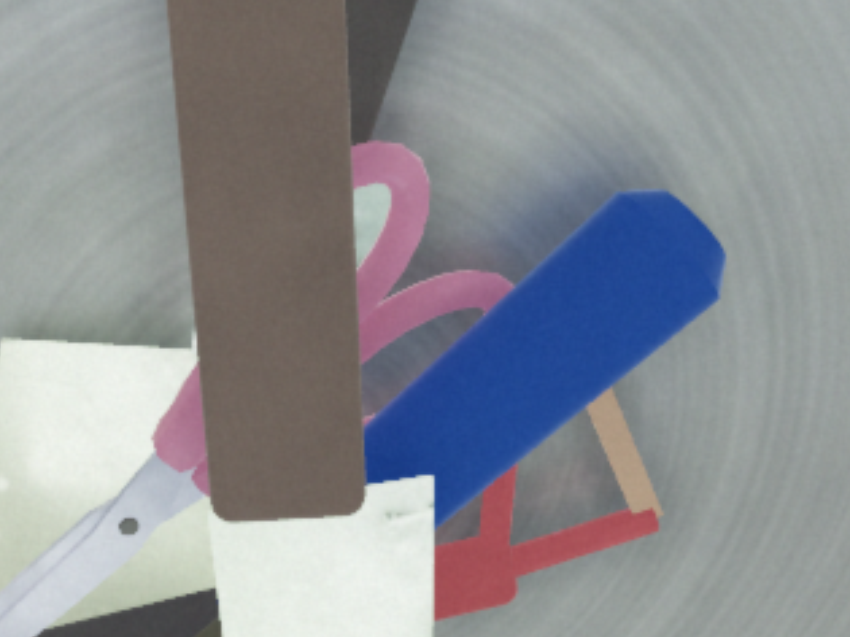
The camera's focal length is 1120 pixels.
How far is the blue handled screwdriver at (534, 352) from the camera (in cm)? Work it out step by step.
Real size: about 2.6 cm
Endpoints: (493, 305), (582, 407)
Apparent size = sqrt((582 - 493)^2 + (407 - 305)^2) = 135 px
Distance = focal length * real size / apparent size = 1120 * 2.6 / 135 = 21.6 cm
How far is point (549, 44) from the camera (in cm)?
21.4
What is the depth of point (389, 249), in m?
0.21
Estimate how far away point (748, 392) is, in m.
0.25
